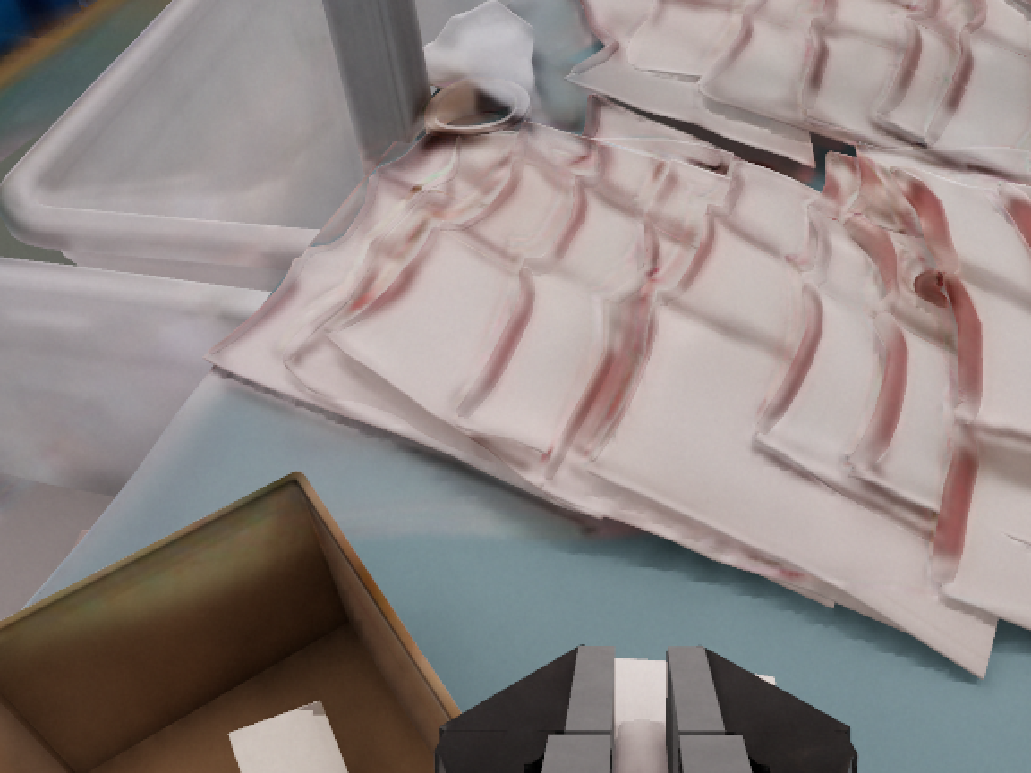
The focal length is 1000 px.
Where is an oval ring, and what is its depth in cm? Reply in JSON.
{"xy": [478, 95], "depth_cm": 77.8}
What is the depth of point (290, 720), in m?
0.395
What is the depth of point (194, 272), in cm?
103.3
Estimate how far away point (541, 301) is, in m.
0.545
